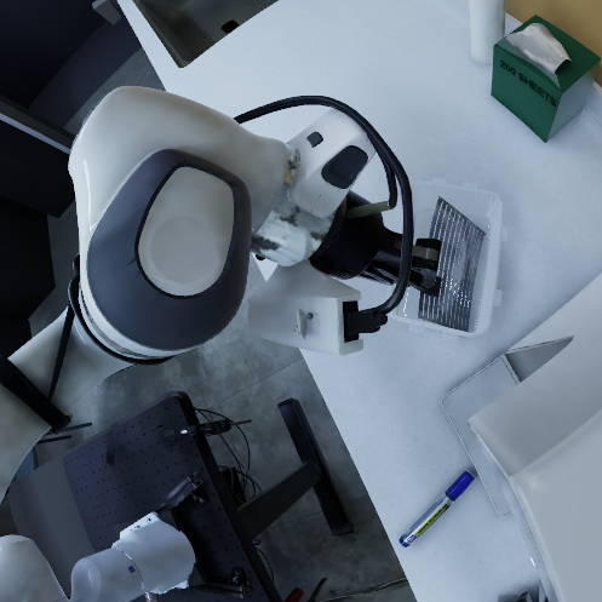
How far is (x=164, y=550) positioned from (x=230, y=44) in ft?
3.594

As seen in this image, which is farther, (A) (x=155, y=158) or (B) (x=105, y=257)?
(A) (x=155, y=158)

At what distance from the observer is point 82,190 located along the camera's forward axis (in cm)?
17.0

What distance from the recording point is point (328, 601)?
1.135 metres

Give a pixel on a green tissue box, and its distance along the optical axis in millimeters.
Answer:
(543,101), 358 millimeters

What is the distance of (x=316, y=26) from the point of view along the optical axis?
1.985 feet

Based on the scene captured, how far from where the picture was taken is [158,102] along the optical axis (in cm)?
18.4

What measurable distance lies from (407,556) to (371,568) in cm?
102.2

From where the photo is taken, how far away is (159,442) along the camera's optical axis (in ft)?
2.286

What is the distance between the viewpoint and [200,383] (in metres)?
1.541

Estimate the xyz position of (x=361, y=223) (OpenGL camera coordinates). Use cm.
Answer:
(4.7, 5.9, -27.1)

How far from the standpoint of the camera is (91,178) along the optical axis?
167mm

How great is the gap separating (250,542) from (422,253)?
650 mm

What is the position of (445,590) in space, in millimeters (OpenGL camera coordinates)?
(216, -392, -361)

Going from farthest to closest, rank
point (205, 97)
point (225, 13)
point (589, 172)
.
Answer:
point (225, 13) → point (205, 97) → point (589, 172)

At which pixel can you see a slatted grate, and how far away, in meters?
(456,240), 0.398 meters

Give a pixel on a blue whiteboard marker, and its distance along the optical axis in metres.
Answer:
(422, 528), 0.381 metres

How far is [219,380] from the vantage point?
59.39 inches

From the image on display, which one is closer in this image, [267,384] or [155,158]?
[155,158]

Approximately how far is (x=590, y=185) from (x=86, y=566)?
0.973 m
